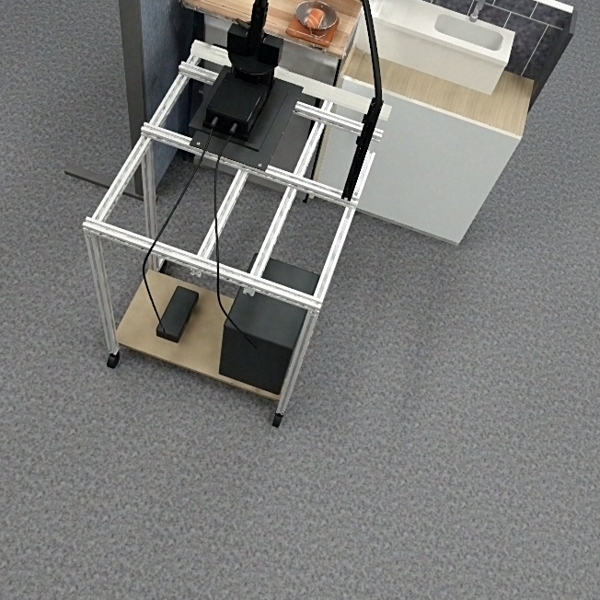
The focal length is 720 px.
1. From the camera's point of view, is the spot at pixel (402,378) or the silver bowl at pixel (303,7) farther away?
spot at pixel (402,378)
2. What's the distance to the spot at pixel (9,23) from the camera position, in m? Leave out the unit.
2.4
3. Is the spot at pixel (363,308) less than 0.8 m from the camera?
Nope.
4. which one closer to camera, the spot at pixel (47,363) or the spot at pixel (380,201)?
spot at pixel (47,363)
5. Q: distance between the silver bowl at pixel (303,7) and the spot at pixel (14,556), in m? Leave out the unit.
1.4
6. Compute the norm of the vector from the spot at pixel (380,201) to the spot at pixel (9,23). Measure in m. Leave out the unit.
1.4
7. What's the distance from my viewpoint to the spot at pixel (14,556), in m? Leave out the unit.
1.6
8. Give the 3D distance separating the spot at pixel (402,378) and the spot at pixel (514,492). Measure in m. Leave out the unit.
0.4
